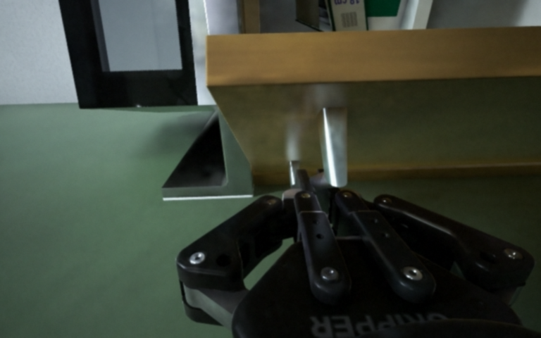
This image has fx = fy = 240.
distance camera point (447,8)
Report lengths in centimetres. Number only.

49.4

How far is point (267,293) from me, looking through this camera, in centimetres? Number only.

7.3

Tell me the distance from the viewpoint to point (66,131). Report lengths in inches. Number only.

26.3

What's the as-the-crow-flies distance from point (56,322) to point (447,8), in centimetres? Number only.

78.5

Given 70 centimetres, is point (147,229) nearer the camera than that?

yes

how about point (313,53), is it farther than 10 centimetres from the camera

no

